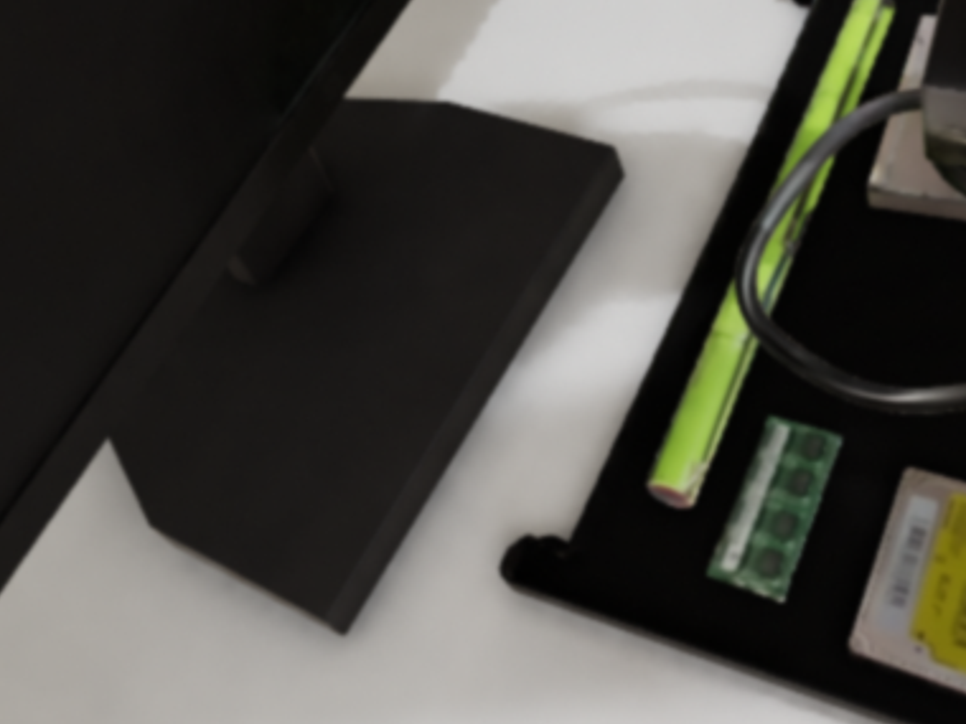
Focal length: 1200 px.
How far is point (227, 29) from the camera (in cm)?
39.2
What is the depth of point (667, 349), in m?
0.486
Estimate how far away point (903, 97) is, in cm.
42.0
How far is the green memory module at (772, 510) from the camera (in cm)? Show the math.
Physical size ≈ 6.7 cm
Endpoints: (744, 589), (803, 424)
Size in pixels = √((803 - 744)² + (589 - 424)²) = 175 px
Distance from the camera = focal length × physical size / size in pixels = 1200 × 6.7 / 175 = 45.9 cm
